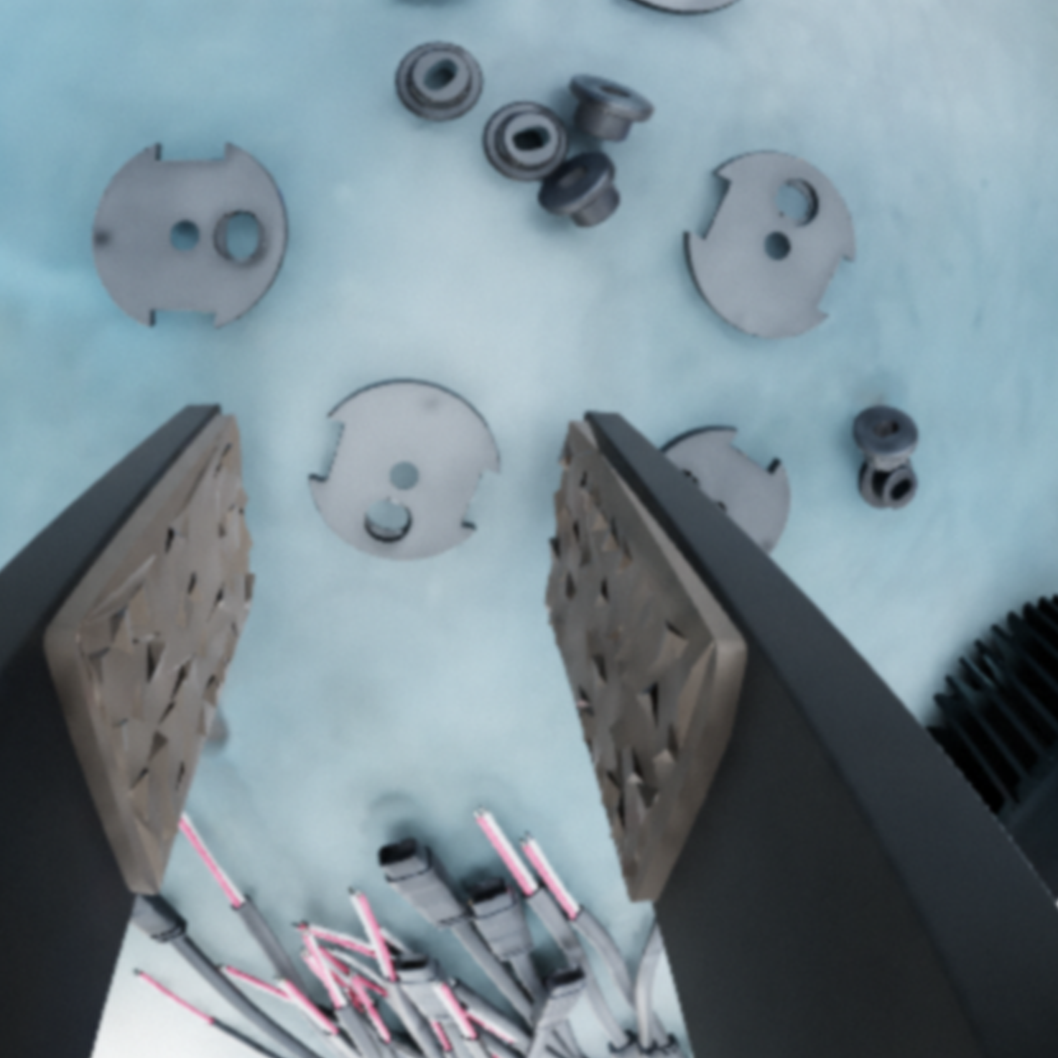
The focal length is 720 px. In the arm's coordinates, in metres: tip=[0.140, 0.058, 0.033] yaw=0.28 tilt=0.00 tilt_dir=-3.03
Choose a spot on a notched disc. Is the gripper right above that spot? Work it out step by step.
Notched disc: at (442, 429)
Spot straight below the gripper: (401, 476)
Error right in the picture ~ 0.005 m
Error up in the picture ~ 0.008 m
Picture right, in the arm's axes = (cos(yaw), sin(yaw)) = (cos(0.28), sin(0.28)) = (0.961, 0.276)
Picture up, in the arm's axes = (-sin(yaw), cos(yaw)) = (-0.276, 0.961)
Move = error right * picture right + error up * picture up = 0.005 * (0.961, 0.276) + 0.008 * (-0.276, 0.961) = (0.003, 0.009) m
Target = tip + move = (0.140, 0.058) + (0.003, 0.009) = (0.143, 0.067) m
Distance to move = sqrt(0.003**2 + 0.009**2) = 0.009 m
Lined up (within 0.02 m)? 0.009 < 0.02, so yes
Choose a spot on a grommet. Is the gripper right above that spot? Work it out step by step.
Grommet: at (536, 166)
Spot straight below the gripper: (401, 476)
Error right in the picture ~ 0.014 m
Error up in the picture ~ 0.040 m
Picture right, in the arm's axes = (cos(yaw), sin(yaw)) = (cos(0.28), sin(0.28)) = (0.961, 0.276)
Picture up, in the arm's axes = (-sin(yaw), cos(yaw)) = (-0.276, 0.961)
Move = error right * picture right + error up * picture up = 0.014 * (0.961, 0.276) + 0.040 * (-0.276, 0.961) = (0.002, 0.042) m
Target = tip + move = (0.140, 0.058) + (0.002, 0.042) = (0.142, 0.100) m
Distance to move = sqrt(0.002**2 + 0.042**2) = 0.042 m
Lined up (within 0.02 m)? 0.042 >= 0.02, so no
